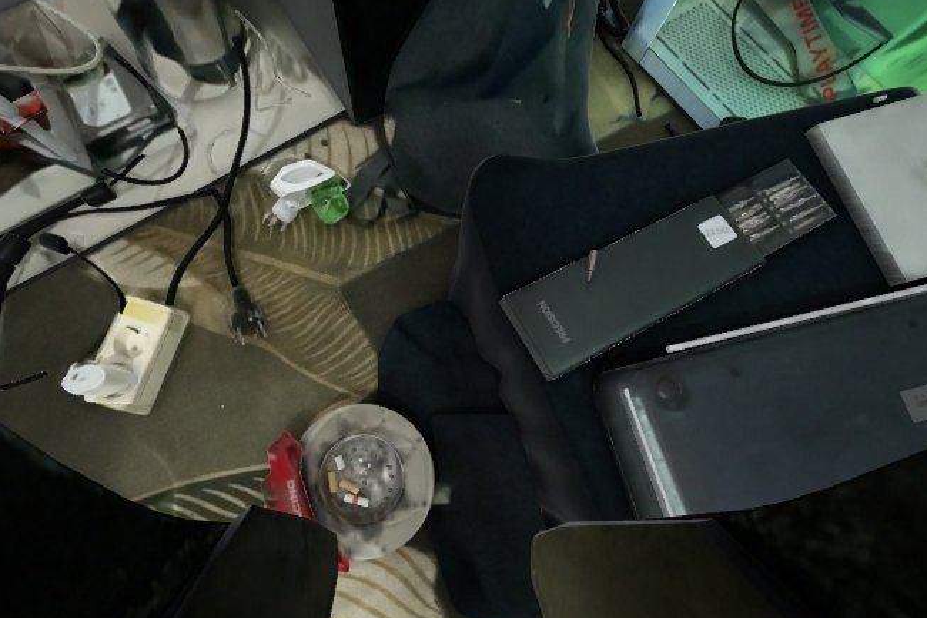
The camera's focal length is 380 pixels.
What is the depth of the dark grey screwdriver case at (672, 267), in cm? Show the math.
Real size ~ 5.6 cm
Endpoints: (649, 225), (692, 303)
Size in the image = sqrt((692 - 649)**2 + (303 - 225)**2) = 89 px
Distance = focal length * real size / size in the image = 380 * 5.6 / 89 = 23.9 cm
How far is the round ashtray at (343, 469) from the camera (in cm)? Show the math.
Real size ~ 14.2 cm
Endpoints: (303, 433), (414, 533)
Size in the image = sqrt((414 - 303)**2 + (533 - 433)**2) = 149 px
Distance = focal length * real size / size in the image = 380 * 14.2 / 149 = 36.2 cm
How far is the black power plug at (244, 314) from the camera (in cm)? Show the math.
Real size ~ 5.6 cm
Endpoints: (236, 289), (252, 335)
Size in the image = sqrt((252 - 236)**2 + (335 - 289)**2) = 49 px
Distance = focal length * real size / size in the image = 380 * 5.6 / 49 = 43.4 cm
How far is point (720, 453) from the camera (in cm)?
20.6
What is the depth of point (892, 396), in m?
0.213
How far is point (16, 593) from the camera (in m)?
0.021
